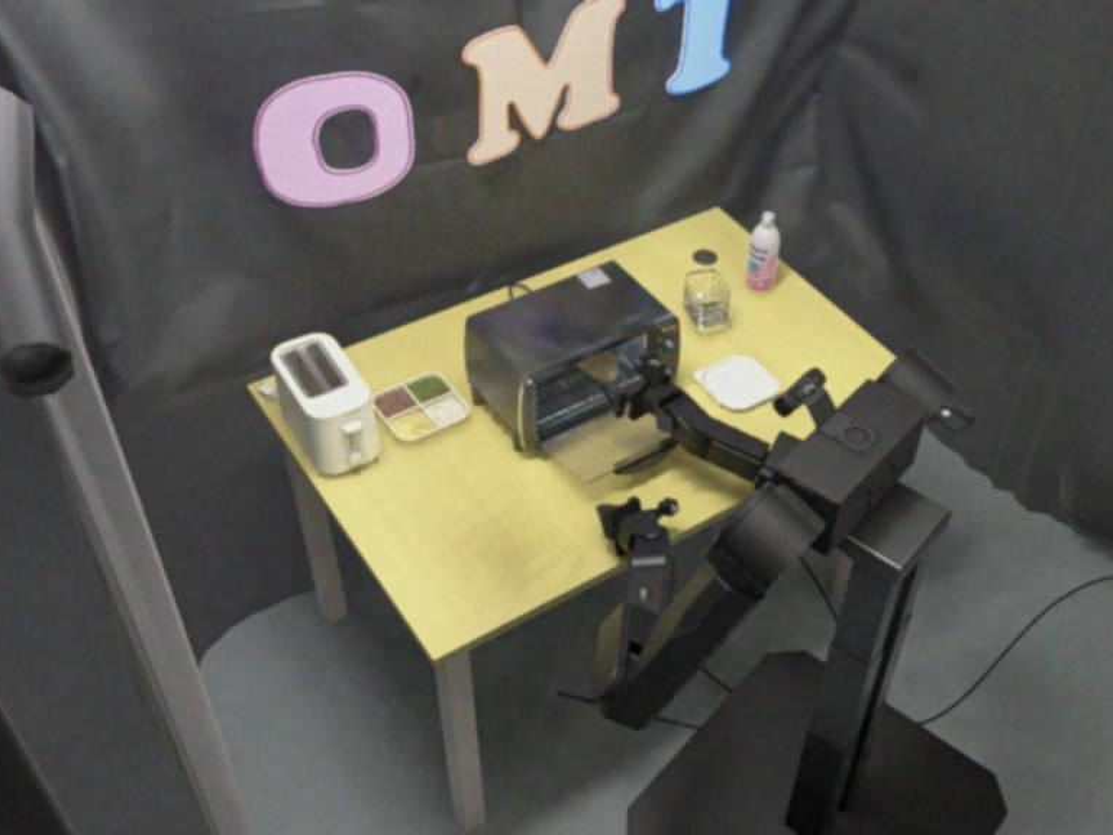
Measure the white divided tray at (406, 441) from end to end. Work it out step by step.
Physical size ~ 15.8 cm
Edge pixels: (385, 423), (456, 392)
Apparent size = sqrt((456 - 385)**2 + (423 - 392)**2) = 77 px
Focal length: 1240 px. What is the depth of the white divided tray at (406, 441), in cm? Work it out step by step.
Distance from the camera = focal length * physical size / apparent size = 1240 * 15.8 / 77 = 254.4 cm
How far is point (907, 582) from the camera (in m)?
1.982
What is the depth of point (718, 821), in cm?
244.7
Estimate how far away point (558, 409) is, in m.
2.489
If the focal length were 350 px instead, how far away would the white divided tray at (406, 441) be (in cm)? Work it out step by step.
Distance from the camera = focal length * physical size / apparent size = 350 * 15.8 / 77 = 71.8 cm
